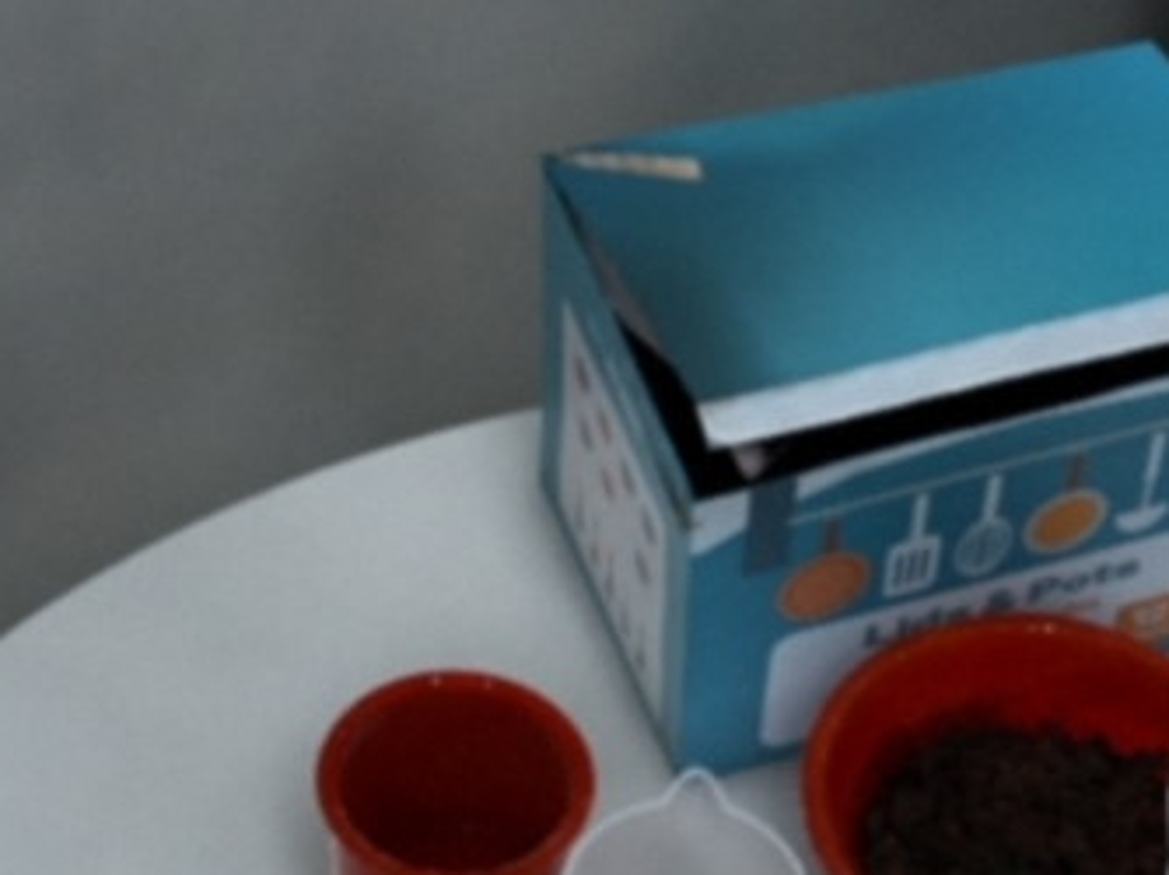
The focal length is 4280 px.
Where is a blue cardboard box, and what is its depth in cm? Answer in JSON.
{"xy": [771, 383], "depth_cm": 137.2}
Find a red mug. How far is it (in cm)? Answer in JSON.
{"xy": [428, 775], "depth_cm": 147.1}
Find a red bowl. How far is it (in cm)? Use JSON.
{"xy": [957, 663], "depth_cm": 151.4}
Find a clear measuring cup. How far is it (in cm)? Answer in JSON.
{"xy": [691, 862], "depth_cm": 143.5}
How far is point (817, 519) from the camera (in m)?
1.43
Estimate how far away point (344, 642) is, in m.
1.54
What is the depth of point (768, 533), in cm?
142.0
